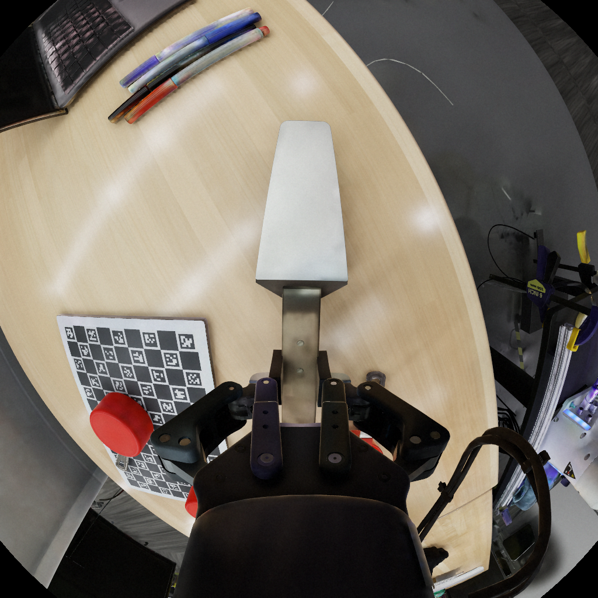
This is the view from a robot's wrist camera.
What depth would a depth sensor at the camera report for the red measuring cup at (107, 419)? Give it in centimetres. Just the number.
20.5
What depth would a depth sensor at the camera report for the metal spatula at (296, 226)? Give it in centimetres. Just the number.
15.8
What depth would a depth sensor at the camera report for the marker at (237, 41)? Give it in centimetres. Just the number.
14.7
What depth would a depth sensor at the camera report for the spot at pixel (410, 437)? Give it in centimetres. Just the number.
9.6
What depth would a depth sensor at the camera report for the spot at pixel (368, 170)? Give it in centimetres. Just the number.
19.1
What depth would a depth sensor at the camera report for the spot at pixel (570, 289)? Give it in centimetres. Just the number.
86.1
How far apart are the metal spatula at (296, 226) and the marker at (237, 41) in real space, point to point? Give it in centimetres. Just the number.
18.6
So which is further, the spot at pixel (77, 222) or the spot at pixel (446, 393)?
spot at pixel (446, 393)
